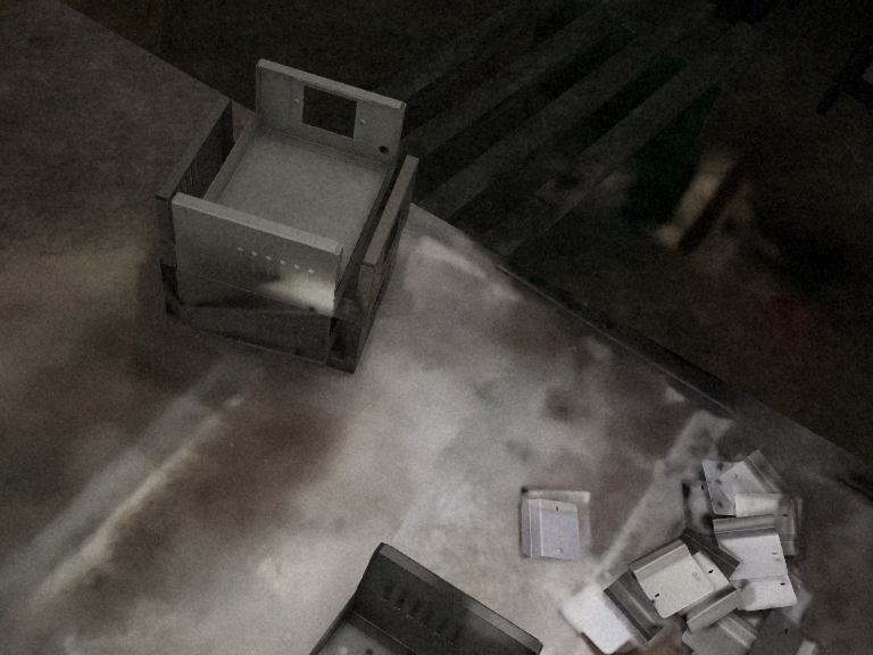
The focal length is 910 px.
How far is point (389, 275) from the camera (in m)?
1.023
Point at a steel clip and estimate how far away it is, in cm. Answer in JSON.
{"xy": [750, 544], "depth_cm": 90.9}
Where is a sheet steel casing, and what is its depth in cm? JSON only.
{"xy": [277, 177], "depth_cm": 94.2}
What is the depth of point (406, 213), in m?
0.951
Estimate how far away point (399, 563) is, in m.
0.728
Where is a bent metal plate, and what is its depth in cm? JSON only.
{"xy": [680, 587], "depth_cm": 87.8}
